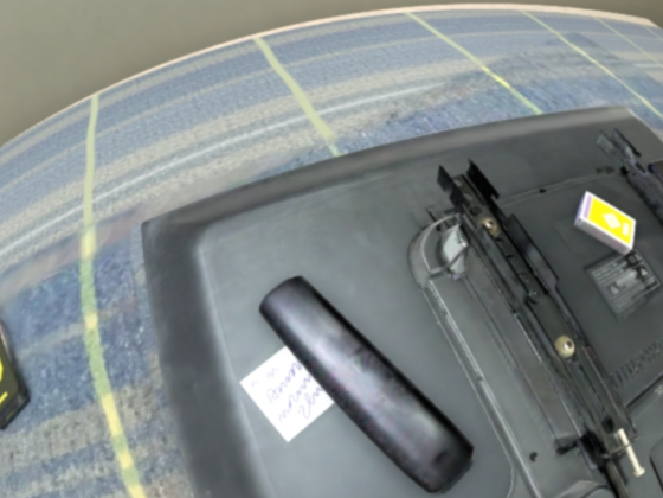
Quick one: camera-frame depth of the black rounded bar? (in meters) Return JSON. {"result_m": 0.236}
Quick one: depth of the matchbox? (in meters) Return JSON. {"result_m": 0.270}
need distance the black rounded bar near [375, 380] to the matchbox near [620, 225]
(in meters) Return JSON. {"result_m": 0.237}
